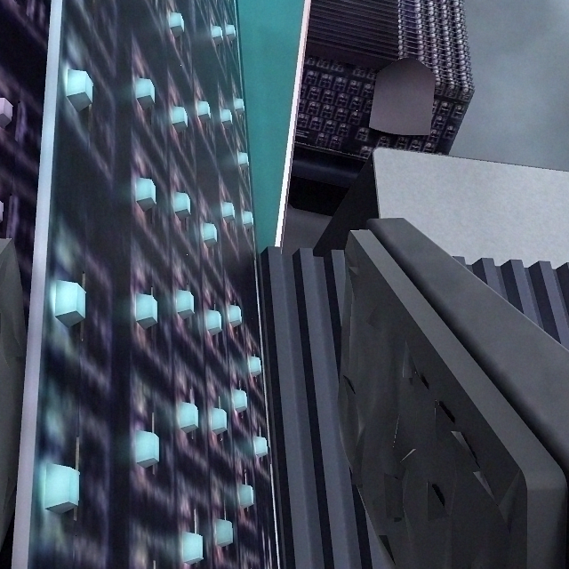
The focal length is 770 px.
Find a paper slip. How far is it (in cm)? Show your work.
Pixel: (405, 82)
Opposite edges: (399, 134), (407, 58)
Size in pixels = √((407 − 399)² + (134 − 58)²) = 76 px
True size ≈ 9.7 cm
Distance = focal length × true size ÷ size in pixels = 770 × 9.7 ÷ 76 = 98.3 cm
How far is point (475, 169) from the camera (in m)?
0.87
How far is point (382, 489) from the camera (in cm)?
6.5
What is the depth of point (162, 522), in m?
0.10
